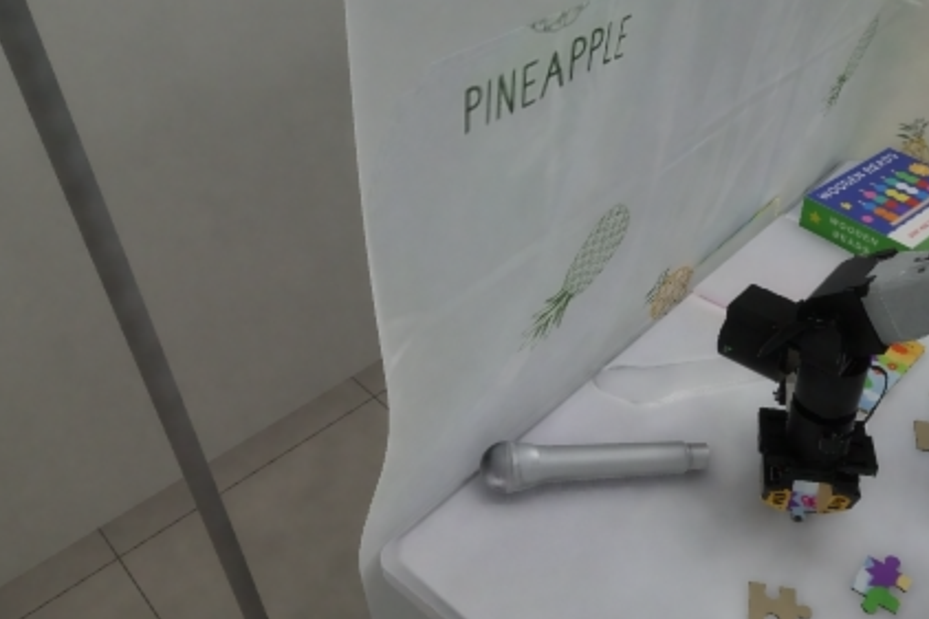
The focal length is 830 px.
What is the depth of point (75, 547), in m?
1.65
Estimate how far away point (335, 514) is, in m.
1.72
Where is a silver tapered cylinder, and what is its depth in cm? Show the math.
Position in the image: (509, 474)
Endpoints: (480, 467), (706, 467)
Apparent span = 706 - 480 = 226 px
True span ~ 23.6 cm
Depth = focal length * true span / apparent span = 830 * 23.6 / 226 = 86.7 cm
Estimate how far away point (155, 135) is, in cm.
143.8
